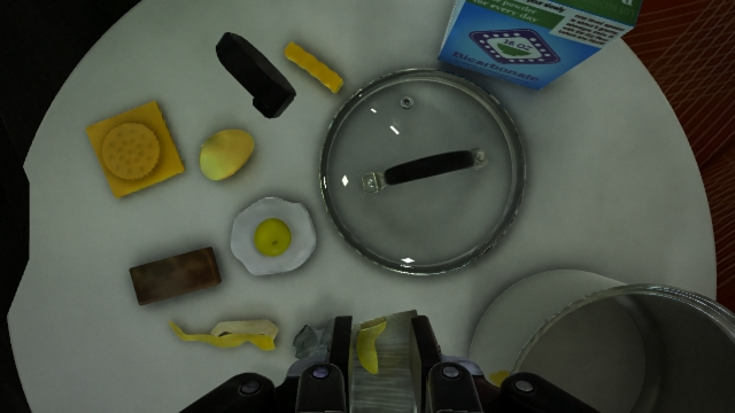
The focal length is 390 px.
- Guess how far the toy fried egg at [283, 246] is from the lens. Give it in inches. A rough figure will do.
= 13
- Could you check if the spot at pixel [697, 264] is closer to the camera than 7 in?
= no
- Camera-to-toy chocolate bar at [186, 269] range in inches? A rough figure will do.
= 13
- I want to know how far the yellow toy fry at [317, 67] is from the camera. Give it in inches. A rough figure will do.
= 12
- Give me the direct distance from the yellow toy fry at [317, 67] to the spot at pixel [346, 380]. Give it in inches. A rough figure will do.
= 10
- Next, the distance between the round toy cracker at [126, 147] and the toy food at [227, 146]. Give it in inches. A rough figure will do.
= 3
